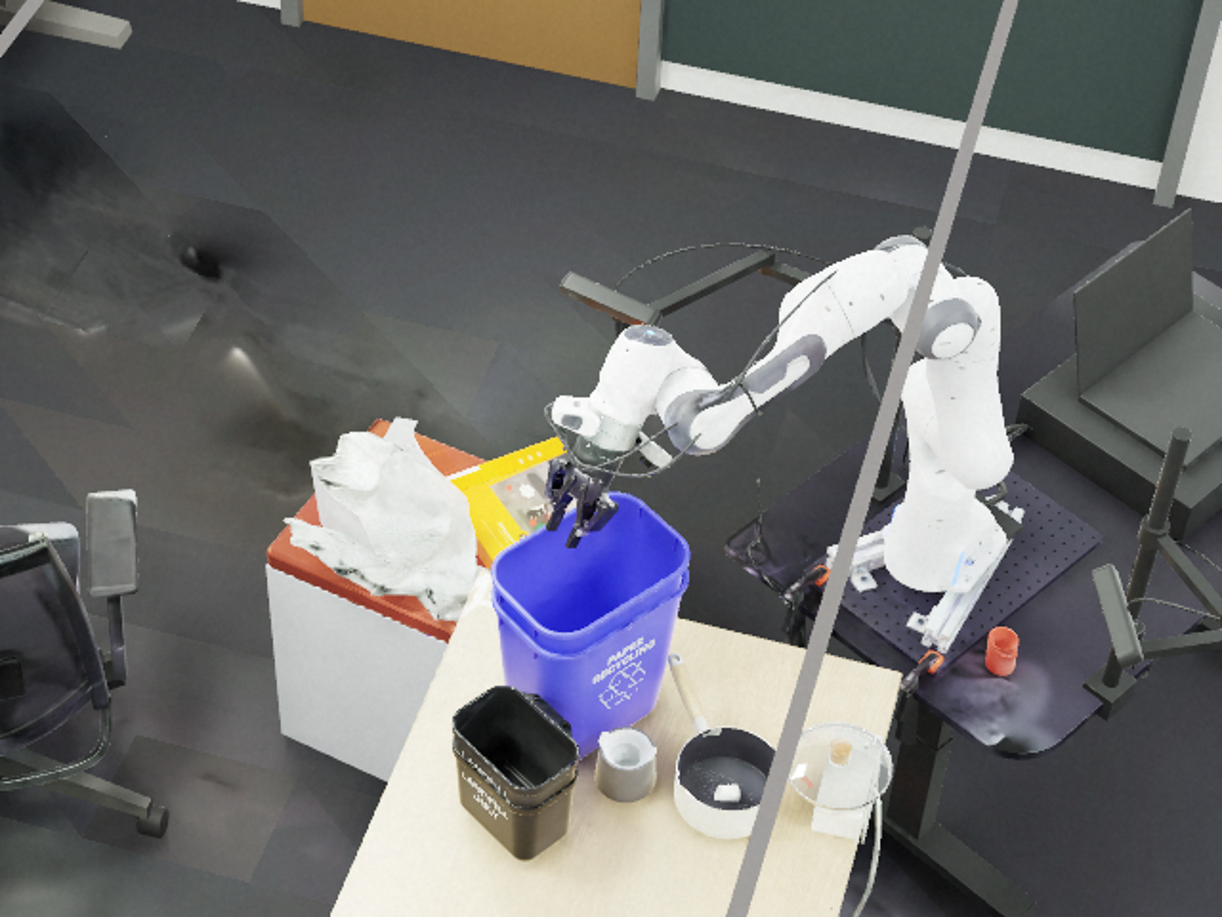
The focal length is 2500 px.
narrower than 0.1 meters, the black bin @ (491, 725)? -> no
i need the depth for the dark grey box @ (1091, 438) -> ~4.44 meters
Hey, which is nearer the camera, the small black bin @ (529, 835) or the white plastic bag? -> the small black bin
